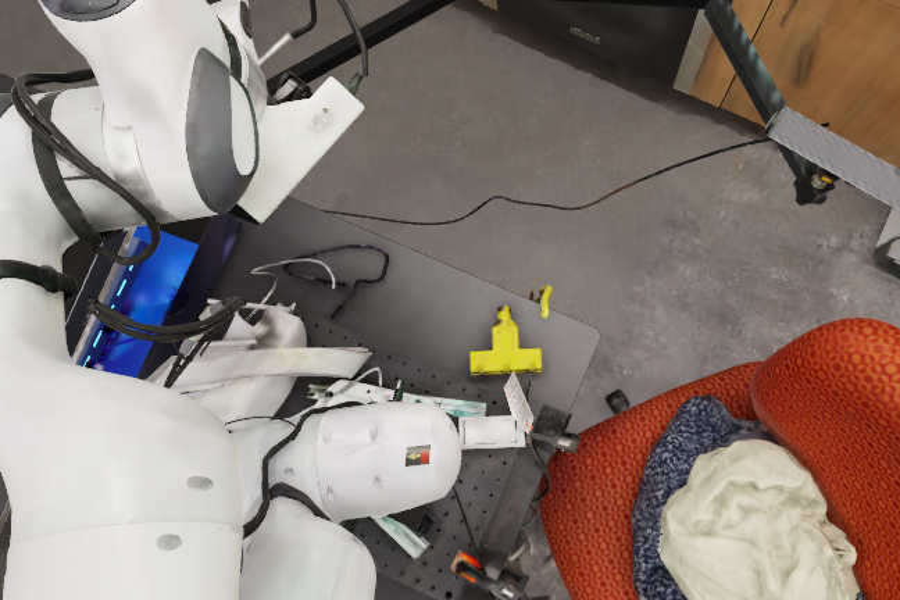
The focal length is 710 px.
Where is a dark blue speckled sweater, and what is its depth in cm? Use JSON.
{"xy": [700, 421], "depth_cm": 126.2}
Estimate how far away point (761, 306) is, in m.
1.866
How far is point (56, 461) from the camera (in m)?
0.354
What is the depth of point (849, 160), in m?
0.728
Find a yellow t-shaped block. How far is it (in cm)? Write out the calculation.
Position in the image: (515, 359)
Opposite edges: (506, 305), (506, 373)
Size in the image = 373 - 305 = 68 px
Physical size: about 10.8 cm
Depth = focal length * physical size / size in the image = 710 * 10.8 / 68 = 112.8 cm
